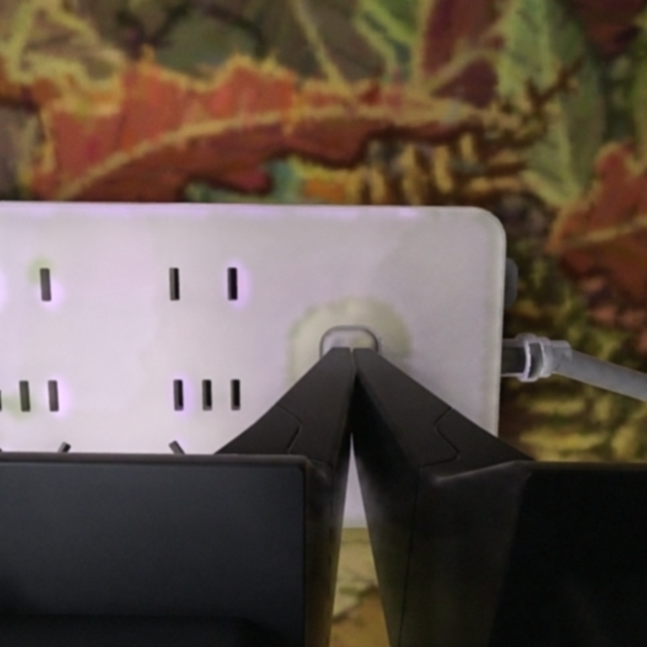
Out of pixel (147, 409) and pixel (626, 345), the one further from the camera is pixel (626, 345).
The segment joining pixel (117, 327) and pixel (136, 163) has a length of 50 mm.
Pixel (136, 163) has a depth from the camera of 139 mm.
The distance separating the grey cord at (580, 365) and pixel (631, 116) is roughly 69 mm.
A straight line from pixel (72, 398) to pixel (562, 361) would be 118 mm long.
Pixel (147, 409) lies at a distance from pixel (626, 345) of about 130 mm.
